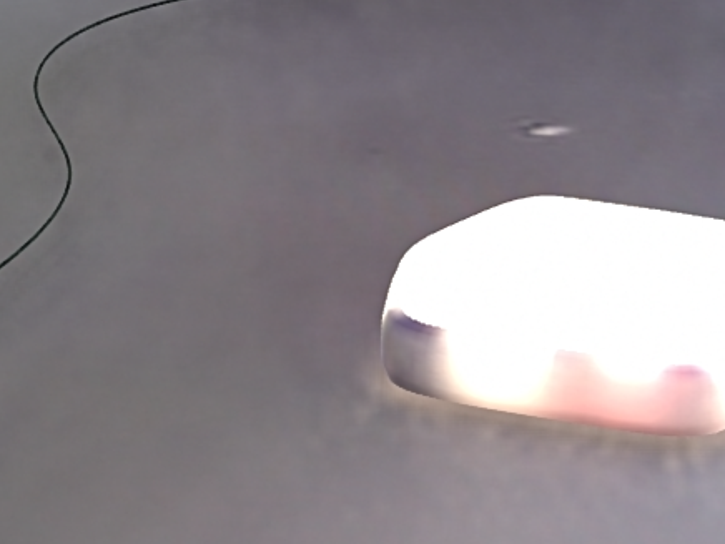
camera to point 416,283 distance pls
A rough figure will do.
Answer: approximately 41 centimetres
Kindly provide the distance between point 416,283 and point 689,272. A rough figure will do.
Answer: approximately 3 centimetres
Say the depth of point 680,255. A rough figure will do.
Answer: approximately 42 centimetres
